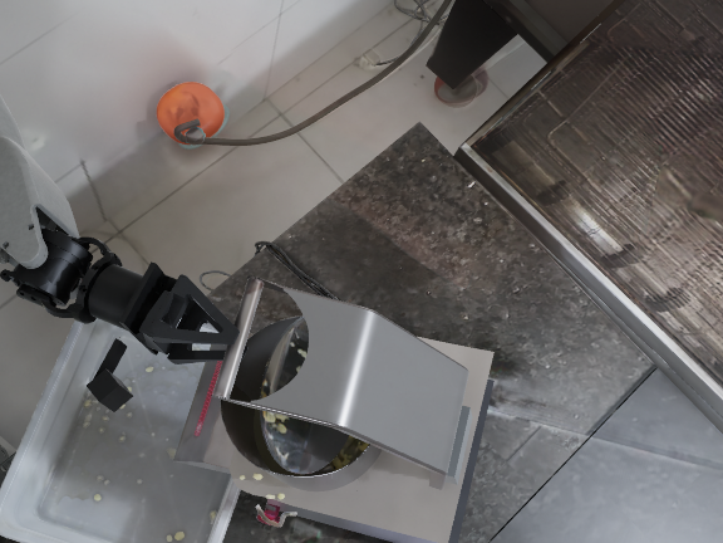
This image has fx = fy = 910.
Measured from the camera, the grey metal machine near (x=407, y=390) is 0.94 metres away.
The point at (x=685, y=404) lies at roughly 1.72 metres from the camera.
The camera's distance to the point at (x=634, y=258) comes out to 1.76 metres.
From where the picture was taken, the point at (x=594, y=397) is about 1.71 metres away.
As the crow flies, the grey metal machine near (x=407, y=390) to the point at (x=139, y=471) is 0.80 metres.
